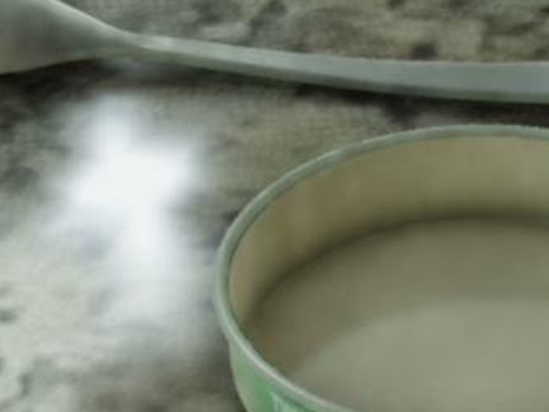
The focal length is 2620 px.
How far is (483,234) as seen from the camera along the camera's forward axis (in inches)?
15.47

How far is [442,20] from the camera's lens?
452 millimetres

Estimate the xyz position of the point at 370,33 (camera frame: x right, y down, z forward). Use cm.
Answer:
(1.6, -3.0, 44.9)

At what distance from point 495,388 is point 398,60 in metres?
0.094

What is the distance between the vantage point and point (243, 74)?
440 mm

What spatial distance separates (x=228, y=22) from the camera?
455 mm

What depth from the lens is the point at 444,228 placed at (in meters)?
0.395

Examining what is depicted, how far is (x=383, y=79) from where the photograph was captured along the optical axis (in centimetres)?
43.1

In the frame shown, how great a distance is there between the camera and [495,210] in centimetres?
39.6

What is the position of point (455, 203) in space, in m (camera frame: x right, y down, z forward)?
(0.027, 0.000, 0.396)

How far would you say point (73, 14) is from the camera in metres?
0.445

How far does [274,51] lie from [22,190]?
0.174 feet

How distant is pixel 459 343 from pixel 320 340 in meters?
0.020

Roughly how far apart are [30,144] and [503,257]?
0.084 meters
